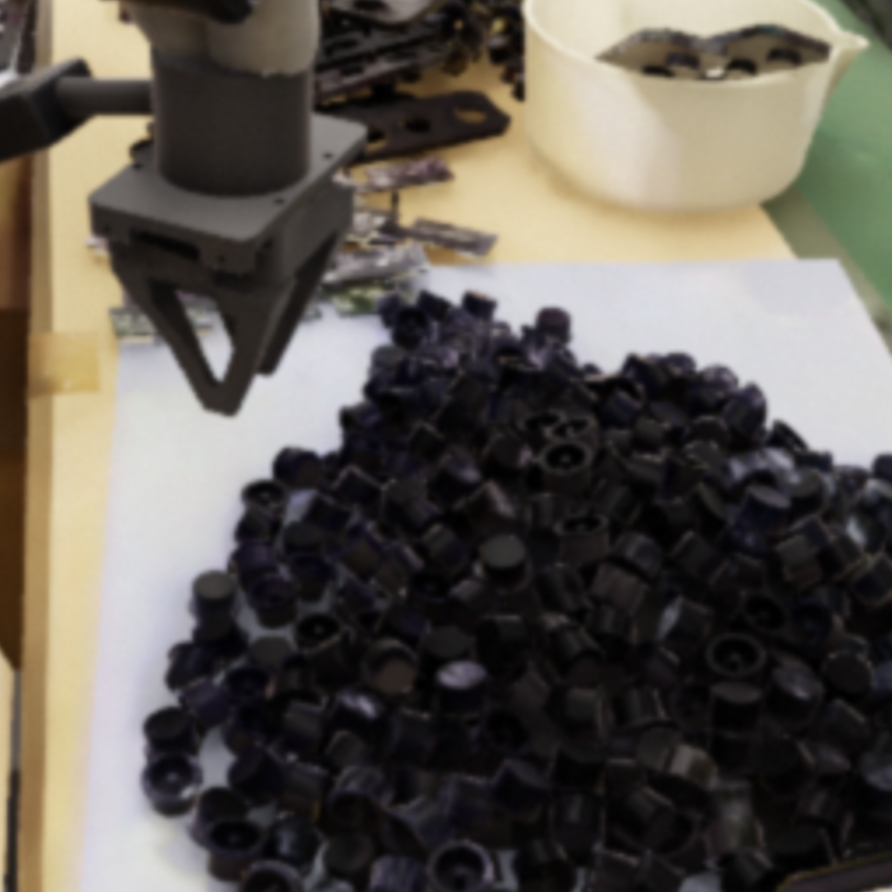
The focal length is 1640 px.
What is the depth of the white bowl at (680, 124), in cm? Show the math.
Real size: about 17.3 cm
Edge pixels: (525, 87), (835, 87)
Size in pixels = 835 - 525 = 310 px
Distance = focal length * real size / size in pixels = 1640 * 17.3 / 310 = 91.5 cm
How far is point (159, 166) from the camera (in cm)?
58.4
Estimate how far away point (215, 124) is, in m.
0.56
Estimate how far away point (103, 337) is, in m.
0.78
